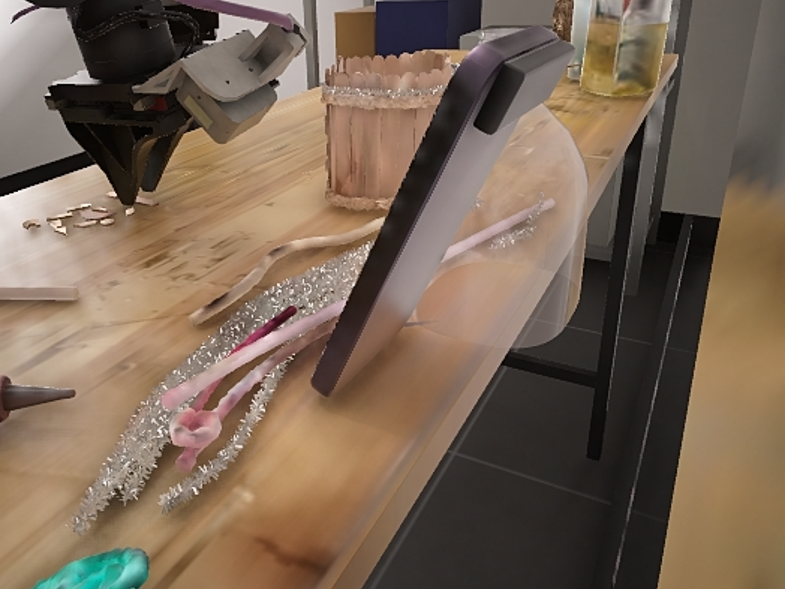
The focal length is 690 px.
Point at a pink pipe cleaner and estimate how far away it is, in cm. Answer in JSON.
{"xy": [295, 327], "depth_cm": 29.9}
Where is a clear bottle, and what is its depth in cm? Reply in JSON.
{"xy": [622, 54], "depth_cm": 75.3}
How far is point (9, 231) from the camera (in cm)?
47.3
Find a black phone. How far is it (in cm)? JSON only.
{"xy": [489, 98], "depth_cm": 19.5}
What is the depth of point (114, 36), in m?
0.404
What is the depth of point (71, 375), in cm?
30.0
